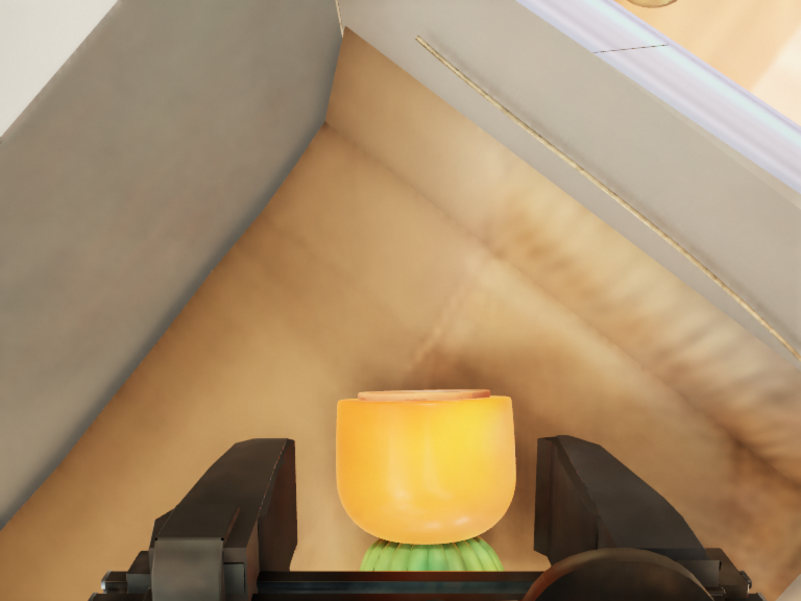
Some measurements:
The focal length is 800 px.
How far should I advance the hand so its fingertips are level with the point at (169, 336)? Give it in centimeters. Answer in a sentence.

Along where the gripper points, the separation between its tips and the point at (169, 336) is 3.1 cm.

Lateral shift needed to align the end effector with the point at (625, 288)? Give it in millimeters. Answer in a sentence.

For the fingers to line up with the point at (625, 288), the hand should shift 42 mm right.

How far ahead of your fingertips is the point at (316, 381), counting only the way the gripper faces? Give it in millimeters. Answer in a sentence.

Moving straight along its axis, the tool tip reaches the level of the point at (316, 381) after 26 mm.

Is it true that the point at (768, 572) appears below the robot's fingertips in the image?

Yes.

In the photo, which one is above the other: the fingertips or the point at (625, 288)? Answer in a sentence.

In the photo, the point at (625, 288) is above the fingertips.

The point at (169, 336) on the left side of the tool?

yes

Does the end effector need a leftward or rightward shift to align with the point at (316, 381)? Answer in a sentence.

Measured against the claw, the point at (316, 381) lies left.

